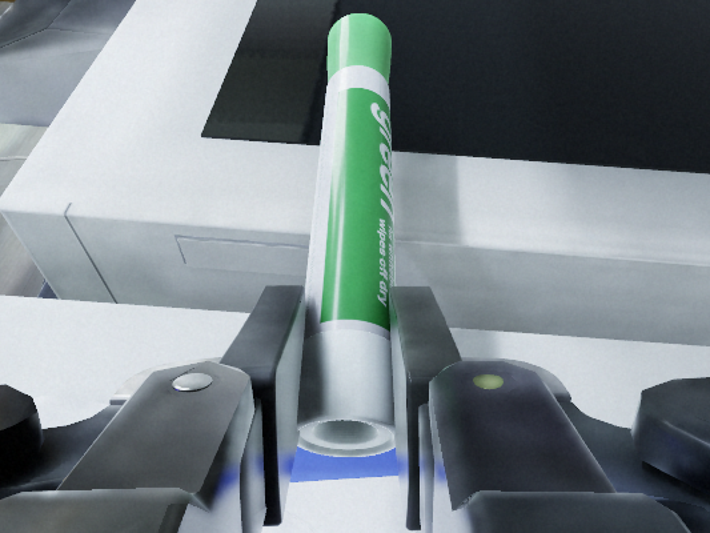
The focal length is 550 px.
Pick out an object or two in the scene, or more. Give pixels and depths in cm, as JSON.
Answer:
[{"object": "green marker", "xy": [356, 285], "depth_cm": 9.6}]

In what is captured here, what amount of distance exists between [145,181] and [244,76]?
0.196ft

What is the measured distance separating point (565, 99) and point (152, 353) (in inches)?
6.33

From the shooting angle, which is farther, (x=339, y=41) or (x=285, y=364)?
(x=339, y=41)

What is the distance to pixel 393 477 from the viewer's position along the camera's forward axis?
13.0 centimetres

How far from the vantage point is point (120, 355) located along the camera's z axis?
150mm

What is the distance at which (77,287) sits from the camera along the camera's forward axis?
192 millimetres

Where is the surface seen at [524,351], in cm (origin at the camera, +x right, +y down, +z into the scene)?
(4.6, 2.3, 15.1)

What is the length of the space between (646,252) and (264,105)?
0.130 meters

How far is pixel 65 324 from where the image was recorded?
156 millimetres

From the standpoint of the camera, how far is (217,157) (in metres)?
0.177

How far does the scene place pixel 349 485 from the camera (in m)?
0.128

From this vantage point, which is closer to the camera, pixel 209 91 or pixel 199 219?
pixel 199 219

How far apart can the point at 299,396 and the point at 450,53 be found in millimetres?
170

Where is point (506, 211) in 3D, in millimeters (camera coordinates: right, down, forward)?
(45, -16, 164)

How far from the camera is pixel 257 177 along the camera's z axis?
0.172m

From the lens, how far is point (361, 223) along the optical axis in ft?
0.347
